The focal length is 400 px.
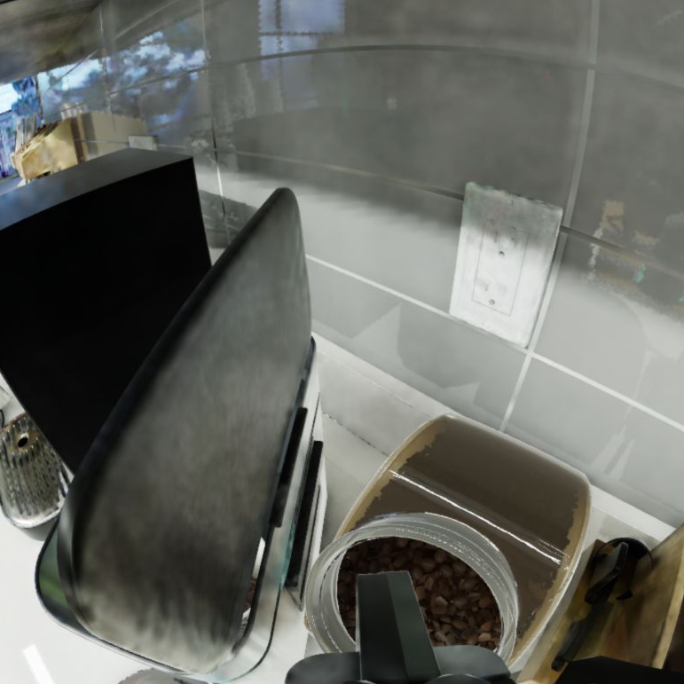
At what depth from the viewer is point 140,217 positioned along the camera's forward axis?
29.7 centimetres

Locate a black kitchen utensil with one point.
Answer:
(566, 652)

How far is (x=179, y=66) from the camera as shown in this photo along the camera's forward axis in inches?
15.62

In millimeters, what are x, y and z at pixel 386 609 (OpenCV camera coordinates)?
(8, 52, 65)

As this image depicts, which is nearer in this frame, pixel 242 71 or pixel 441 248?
pixel 441 248

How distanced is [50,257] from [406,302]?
0.302m

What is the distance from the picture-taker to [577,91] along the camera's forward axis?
16.7 centimetres

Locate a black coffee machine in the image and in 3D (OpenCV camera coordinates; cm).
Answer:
(38, 313), at (-24.6, -2.1, 25.9)

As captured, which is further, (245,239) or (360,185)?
(360,185)

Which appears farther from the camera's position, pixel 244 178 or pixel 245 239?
pixel 244 178

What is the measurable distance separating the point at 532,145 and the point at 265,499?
0.813ft

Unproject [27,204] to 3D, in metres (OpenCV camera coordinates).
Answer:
(-0.271, -0.115, 0.255)

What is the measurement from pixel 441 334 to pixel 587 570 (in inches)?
8.76

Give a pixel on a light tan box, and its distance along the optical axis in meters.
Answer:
(52,137), 0.740 meters

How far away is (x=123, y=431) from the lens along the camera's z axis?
79 mm

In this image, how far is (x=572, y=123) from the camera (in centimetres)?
18.0

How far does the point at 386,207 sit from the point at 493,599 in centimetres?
30.9

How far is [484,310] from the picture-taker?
286 millimetres

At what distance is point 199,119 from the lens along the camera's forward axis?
0.423 m

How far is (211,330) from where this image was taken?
124 millimetres
